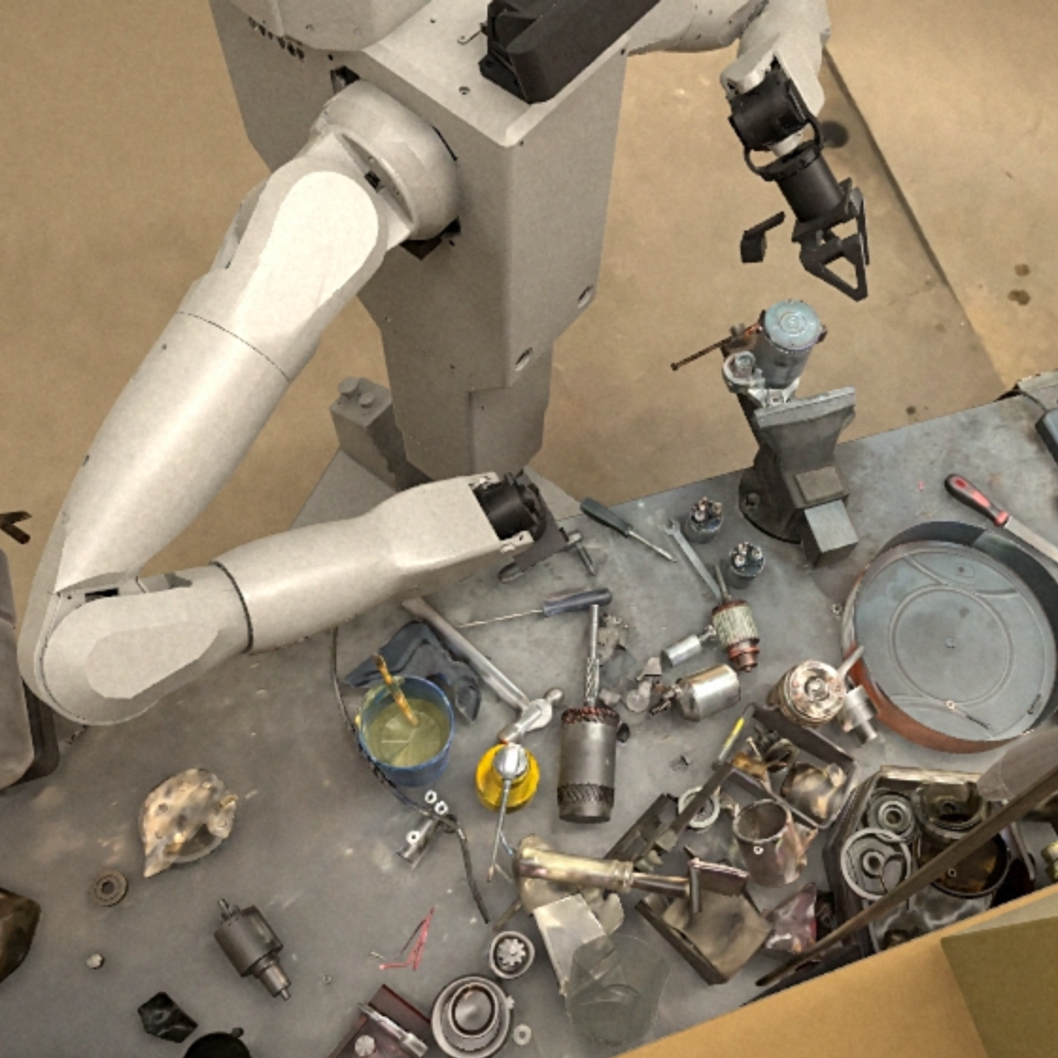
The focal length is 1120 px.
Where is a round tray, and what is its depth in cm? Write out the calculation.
Pixel: (977, 592)
Edges: (874, 556), (1041, 723)
Size in the image = sqrt((1041 - 874)**2 + (723 - 556)**2) = 236 px
Physical size ~ 32.3 cm
Distance from the camera = focal length * physical size / size in the image = 1120 * 32.3 / 236 = 153.3 cm
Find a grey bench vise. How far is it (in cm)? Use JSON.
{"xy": [788, 448], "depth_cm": 152.7}
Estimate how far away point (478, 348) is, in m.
1.312
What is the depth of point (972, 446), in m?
1.721
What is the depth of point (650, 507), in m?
1.617
